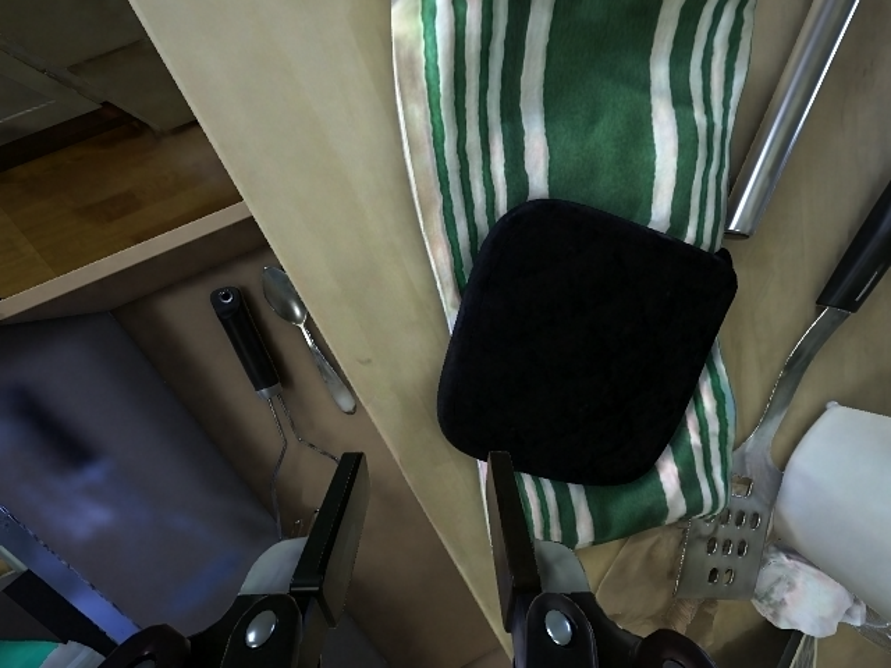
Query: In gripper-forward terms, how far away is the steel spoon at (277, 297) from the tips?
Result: 23.1 cm
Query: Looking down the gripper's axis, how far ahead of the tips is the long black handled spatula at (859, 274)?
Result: 12.3 cm
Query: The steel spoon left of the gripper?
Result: Yes
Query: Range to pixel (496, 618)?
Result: 23.2 cm
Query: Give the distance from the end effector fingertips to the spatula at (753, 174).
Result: 24.6 cm
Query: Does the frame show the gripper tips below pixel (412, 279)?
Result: Yes
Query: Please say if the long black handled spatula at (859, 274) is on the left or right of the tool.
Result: Right
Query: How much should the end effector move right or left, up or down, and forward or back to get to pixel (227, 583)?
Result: Left 21.8 cm; down 27.0 cm; forward 8.2 cm
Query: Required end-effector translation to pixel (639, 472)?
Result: Right 13.8 cm; down 8.0 cm; forward 6.2 cm
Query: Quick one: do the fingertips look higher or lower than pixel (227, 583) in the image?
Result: Higher
